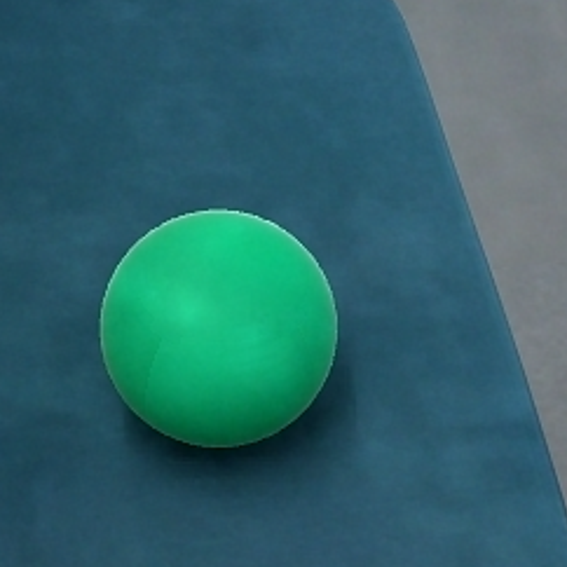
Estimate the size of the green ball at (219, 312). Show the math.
True size ≈ 6.3 cm
Endpoints: (219, 210), (219, 447)
Size in pixels = 447 − 210 = 237 px
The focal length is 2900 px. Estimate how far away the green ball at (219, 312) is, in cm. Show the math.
Depth = focal length × true size ÷ size in pixels = 2900 × 6.3 ÷ 237 = 77.1 cm
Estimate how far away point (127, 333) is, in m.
0.76
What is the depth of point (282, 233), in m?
0.77
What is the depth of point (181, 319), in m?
0.75
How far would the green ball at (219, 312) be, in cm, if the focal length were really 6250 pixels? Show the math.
Depth = focal length × true size ÷ size in pixels = 6250 × 6.3 ÷ 237 = 166.1 cm
